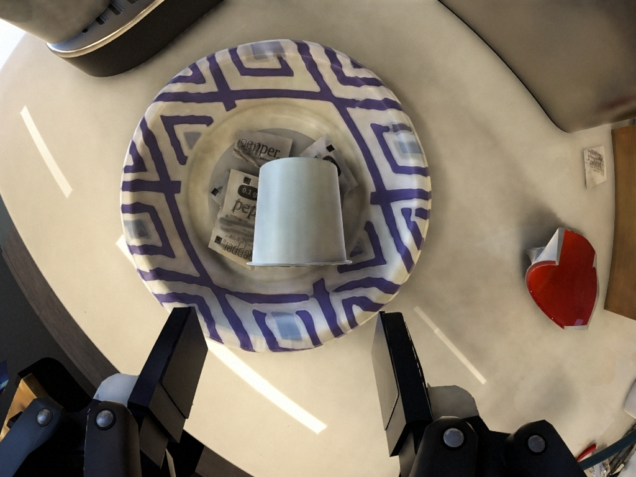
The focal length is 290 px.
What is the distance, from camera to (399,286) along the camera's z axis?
5.05 inches

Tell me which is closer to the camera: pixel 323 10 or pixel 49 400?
pixel 49 400

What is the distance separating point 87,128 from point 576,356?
0.449 m

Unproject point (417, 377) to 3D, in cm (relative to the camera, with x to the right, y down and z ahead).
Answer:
(2.3, 3.2, 6.0)

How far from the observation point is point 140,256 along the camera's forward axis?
121mm

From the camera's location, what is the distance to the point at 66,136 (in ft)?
0.488

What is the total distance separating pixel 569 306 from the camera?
160 mm

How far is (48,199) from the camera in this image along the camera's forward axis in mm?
152

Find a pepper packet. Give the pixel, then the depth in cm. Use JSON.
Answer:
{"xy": [255, 148], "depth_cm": 15.3}

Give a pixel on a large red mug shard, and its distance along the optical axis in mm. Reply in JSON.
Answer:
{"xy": [570, 253], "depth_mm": 168}

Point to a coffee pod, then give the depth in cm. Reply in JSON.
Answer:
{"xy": [300, 214], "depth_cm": 11.7}

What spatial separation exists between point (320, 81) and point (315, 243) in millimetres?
81

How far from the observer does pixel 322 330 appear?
0.423 ft

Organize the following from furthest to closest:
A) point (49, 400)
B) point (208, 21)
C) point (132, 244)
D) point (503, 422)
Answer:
point (503, 422), point (208, 21), point (132, 244), point (49, 400)

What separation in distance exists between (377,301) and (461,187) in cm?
9.4

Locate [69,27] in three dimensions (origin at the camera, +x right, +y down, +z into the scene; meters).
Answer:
(-0.144, -0.122, 0.093)

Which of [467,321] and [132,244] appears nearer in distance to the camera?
[132,244]

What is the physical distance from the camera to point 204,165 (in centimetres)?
15.3

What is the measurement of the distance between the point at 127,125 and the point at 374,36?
0.170m

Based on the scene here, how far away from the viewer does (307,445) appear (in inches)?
6.92
